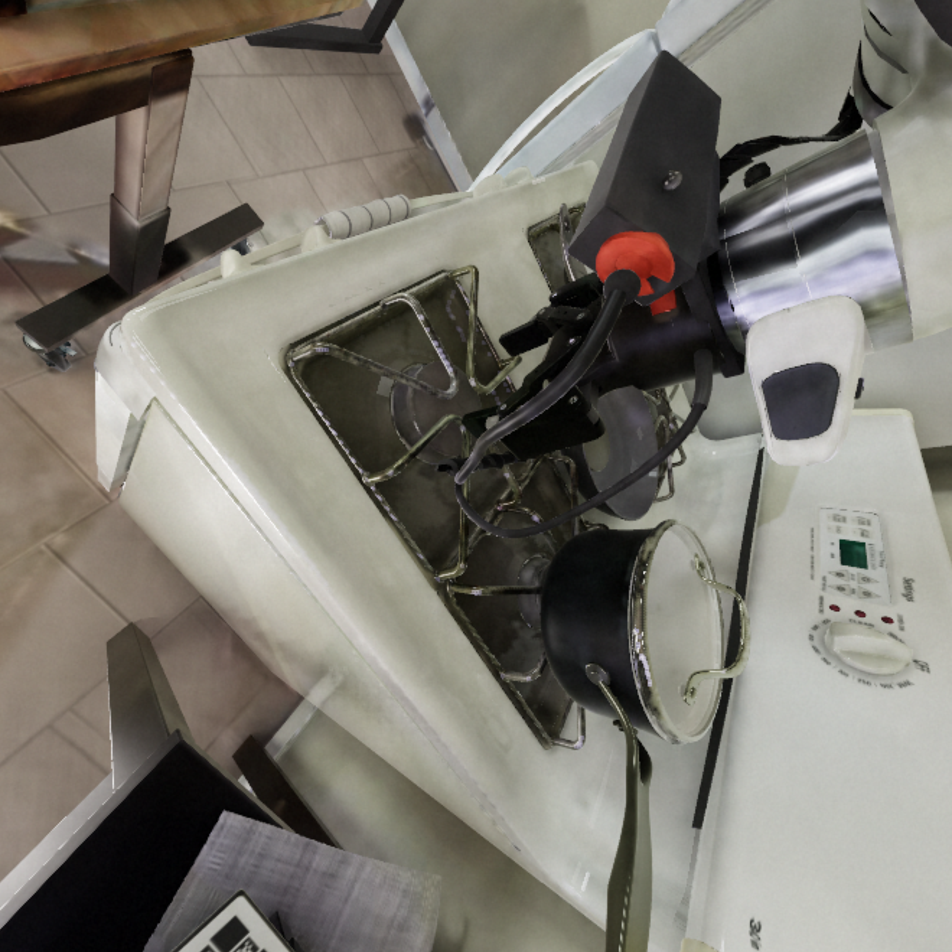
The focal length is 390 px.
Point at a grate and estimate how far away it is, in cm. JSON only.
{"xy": [514, 362], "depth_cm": 38.4}
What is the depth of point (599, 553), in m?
0.329
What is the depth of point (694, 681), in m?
0.295
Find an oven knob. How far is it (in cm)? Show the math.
Location: (858, 641)
Endpoints: (860, 671), (874, 629)
Size in the image = sqrt((874 - 860)^2 + (671 - 629)^2) = 44 px
Actual size: about 4.0 cm
Depth = focal length * actual size / size in the image = 390 * 4.0 / 44 = 35.5 cm
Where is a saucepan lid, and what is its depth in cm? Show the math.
Location: (667, 671)
Endpoints: (690, 525), (690, 742)
Size in the image = 742 - 525 = 217 px
Actual size: about 17.0 cm
Depth = focal length * actual size / size in the image = 390 * 17.0 / 217 = 30.6 cm
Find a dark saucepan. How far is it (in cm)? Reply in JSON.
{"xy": [587, 593], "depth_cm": 31.1}
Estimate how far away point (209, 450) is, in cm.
24.0
